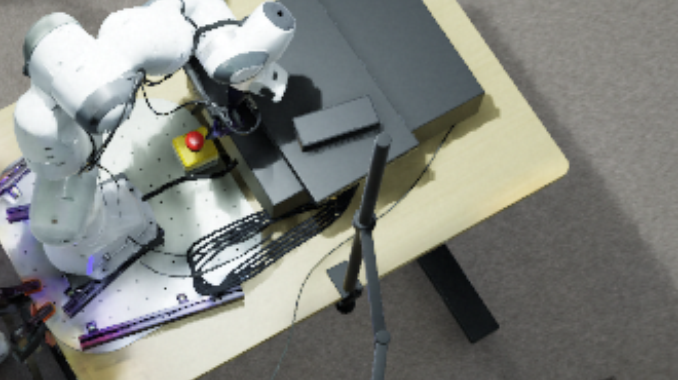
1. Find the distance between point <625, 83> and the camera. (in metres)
4.82
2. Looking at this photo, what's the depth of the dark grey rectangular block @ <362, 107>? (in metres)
3.37
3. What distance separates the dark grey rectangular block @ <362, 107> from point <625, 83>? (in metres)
1.63
